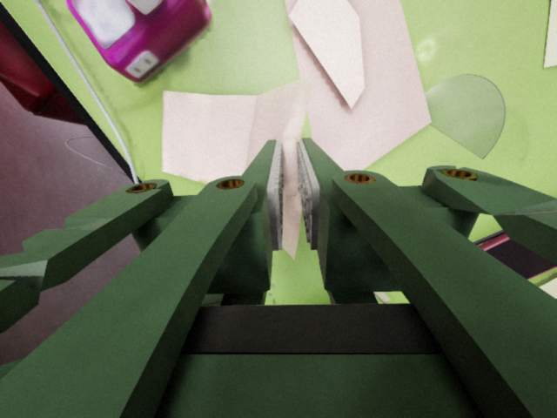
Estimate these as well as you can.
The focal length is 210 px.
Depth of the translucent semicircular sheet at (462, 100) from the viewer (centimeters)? Around 19.8 cm.
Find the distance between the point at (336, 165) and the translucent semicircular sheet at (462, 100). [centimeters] About 22.4 cm.
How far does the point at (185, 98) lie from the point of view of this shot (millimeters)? I'd estimate 207 mm.
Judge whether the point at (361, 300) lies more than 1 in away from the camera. yes
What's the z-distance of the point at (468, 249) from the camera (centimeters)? The depth is 2.3 cm.
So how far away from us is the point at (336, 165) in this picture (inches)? Approximately 2.6 in.
